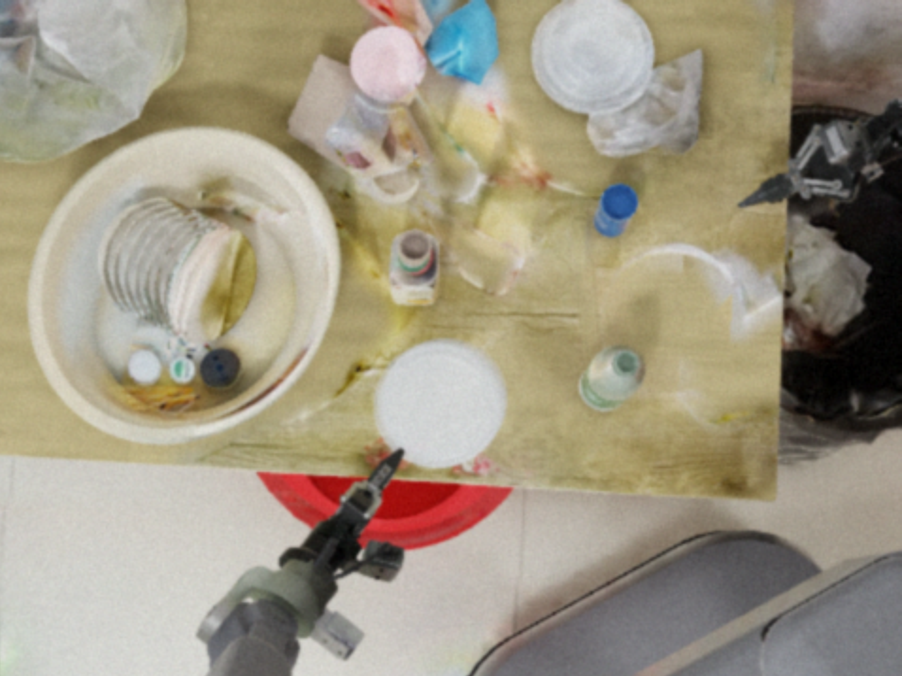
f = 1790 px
### Tell me how wide the pink container located at (389, 55) is. Answer in feet. Return JSON.
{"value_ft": 0.3}

### What distance separates the blue shaker located at (614, 210) from the camera in feet? Return JSON.
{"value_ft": 6.7}

### Can you tell how far the pink container located at (389, 55) is from the camera in feet? Return JSON.
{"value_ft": 6.7}

